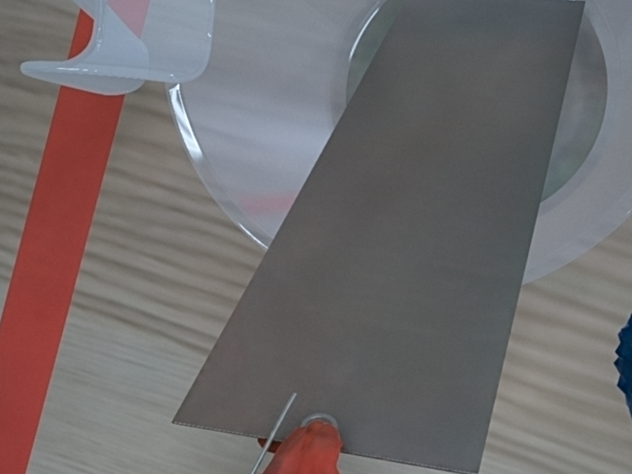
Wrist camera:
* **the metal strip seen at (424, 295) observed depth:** 161 mm
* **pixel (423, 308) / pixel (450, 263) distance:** 12 mm
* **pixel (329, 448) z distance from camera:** 134 mm
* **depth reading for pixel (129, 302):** 282 mm
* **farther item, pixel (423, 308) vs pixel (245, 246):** pixel (245, 246)
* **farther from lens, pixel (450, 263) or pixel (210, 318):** pixel (210, 318)
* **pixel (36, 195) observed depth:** 289 mm
